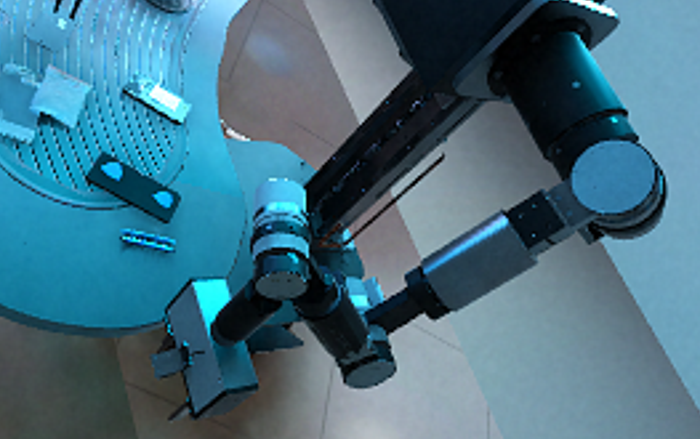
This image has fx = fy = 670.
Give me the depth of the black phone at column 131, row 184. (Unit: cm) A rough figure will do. Maybe 101cm.
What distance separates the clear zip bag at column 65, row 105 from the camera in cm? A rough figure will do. I'd estimate 102cm.
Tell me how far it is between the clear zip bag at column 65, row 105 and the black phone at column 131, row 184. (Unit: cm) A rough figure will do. approx 16cm
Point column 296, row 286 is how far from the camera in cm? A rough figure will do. The depth is 65cm.
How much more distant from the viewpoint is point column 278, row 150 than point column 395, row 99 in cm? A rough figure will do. About 35cm further away.
